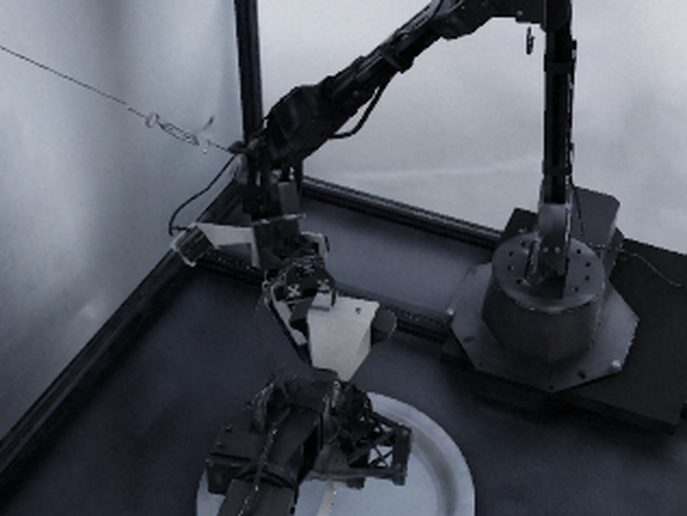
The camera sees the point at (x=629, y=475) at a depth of 1.071 m.
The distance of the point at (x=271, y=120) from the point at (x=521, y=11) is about 0.290 m.
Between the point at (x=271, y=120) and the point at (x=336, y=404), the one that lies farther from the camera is the point at (x=271, y=120).
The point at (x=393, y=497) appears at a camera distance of 1.056 m.
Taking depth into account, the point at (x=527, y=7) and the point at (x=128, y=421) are 0.585 m apart.
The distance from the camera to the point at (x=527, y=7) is 0.882 m.
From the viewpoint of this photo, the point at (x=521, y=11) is 0.884 m away.
